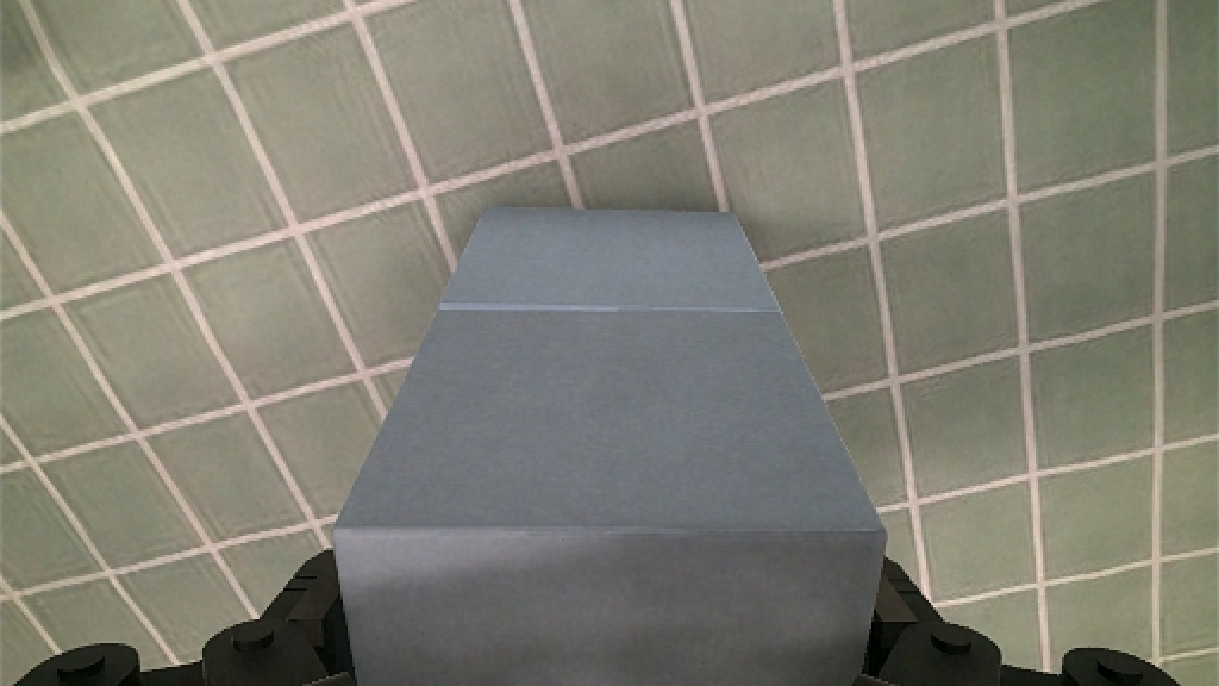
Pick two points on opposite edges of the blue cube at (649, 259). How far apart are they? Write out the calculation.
True span: about 6.9 cm
Edges: (459, 257), (756, 261)
Apparent span = sqrt((756 - 459)^2 + (261 - 257)^2) = 297 px
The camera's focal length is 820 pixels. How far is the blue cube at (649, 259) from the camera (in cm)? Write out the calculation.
Distance = focal length * true span / apparent span = 820 * 6.9 / 297 = 19.1 cm
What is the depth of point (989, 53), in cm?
21.1
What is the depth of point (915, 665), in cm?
10.0
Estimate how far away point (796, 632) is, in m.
0.109
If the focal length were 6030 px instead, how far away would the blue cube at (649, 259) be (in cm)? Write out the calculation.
Distance = focal length * true span / apparent span = 6030 * 6.9 / 297 = 140.1 cm
